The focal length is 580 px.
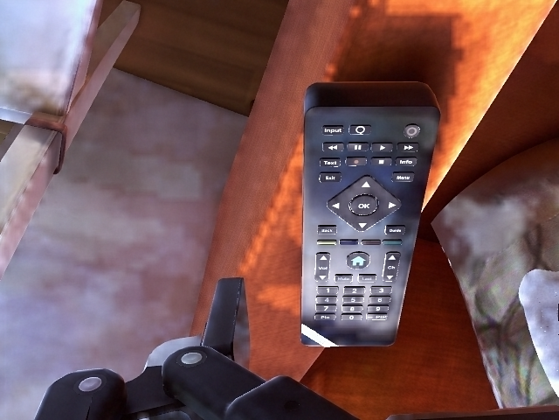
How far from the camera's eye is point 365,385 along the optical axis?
435mm

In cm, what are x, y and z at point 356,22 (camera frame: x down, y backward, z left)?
(-7.8, -24.2, -3.2)

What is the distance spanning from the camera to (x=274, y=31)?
910mm

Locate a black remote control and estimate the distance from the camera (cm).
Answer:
(389,143), 24.0 cm

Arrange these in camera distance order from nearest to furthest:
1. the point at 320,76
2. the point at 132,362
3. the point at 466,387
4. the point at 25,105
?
1. the point at 320,76
2. the point at 466,387
3. the point at 25,105
4. the point at 132,362

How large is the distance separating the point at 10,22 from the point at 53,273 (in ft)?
0.837

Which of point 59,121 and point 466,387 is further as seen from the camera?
point 59,121

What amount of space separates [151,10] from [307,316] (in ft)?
2.315

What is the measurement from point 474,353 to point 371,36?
325 millimetres

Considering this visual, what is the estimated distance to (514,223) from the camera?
0.446 m

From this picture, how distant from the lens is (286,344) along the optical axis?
37.8cm

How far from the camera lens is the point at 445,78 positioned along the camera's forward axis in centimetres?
25.1

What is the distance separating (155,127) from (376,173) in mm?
653

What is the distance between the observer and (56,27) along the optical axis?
46.9cm

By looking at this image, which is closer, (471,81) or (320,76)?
(471,81)

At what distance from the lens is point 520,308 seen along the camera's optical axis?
0.405 meters

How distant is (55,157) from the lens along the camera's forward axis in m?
0.512

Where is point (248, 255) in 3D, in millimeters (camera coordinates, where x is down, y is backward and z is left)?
(26, -336, 18)
